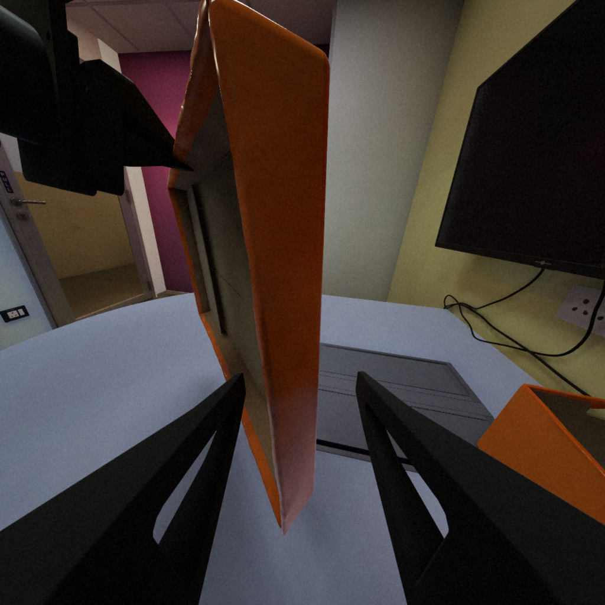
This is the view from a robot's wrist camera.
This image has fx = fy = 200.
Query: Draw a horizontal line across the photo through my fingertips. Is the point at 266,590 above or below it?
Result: below
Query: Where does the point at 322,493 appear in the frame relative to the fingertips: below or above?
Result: below
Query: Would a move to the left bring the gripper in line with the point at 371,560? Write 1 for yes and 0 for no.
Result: 0
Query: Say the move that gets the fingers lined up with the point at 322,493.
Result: right by 2.9 centimeters; down by 27.2 centimeters
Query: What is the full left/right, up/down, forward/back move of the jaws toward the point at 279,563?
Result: left by 2.4 centimeters; down by 26.8 centimeters; forward by 0.8 centimeters
